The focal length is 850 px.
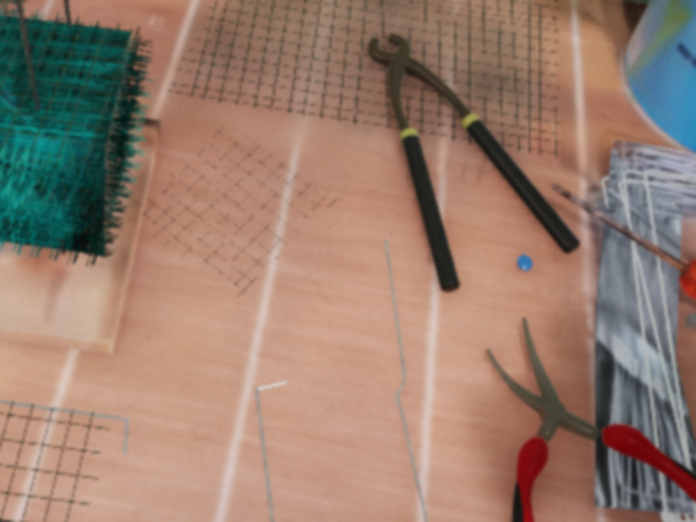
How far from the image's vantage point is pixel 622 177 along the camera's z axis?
66.4cm

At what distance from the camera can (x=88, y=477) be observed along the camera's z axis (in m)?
0.50

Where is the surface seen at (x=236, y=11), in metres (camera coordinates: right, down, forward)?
(-0.094, -0.211, 0.701)

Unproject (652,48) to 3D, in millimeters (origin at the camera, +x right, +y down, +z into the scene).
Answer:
(241, -169, 678)

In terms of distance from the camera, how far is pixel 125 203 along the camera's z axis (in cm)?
57.6

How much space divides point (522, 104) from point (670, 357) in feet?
0.75

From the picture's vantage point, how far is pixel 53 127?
0.44 meters

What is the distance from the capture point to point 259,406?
0.53 metres

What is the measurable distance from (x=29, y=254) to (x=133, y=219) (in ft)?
0.23

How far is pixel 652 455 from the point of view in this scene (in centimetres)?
53.5

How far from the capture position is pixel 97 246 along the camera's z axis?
0.54m

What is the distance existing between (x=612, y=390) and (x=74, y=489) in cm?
34.1

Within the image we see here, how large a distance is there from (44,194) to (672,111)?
48.2 cm

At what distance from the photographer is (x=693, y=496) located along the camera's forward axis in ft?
1.74

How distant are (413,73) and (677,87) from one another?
0.666 feet

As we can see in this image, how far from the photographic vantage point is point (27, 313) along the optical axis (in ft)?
1.73

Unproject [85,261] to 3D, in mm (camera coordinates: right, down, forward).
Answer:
(-172, 0, 550)
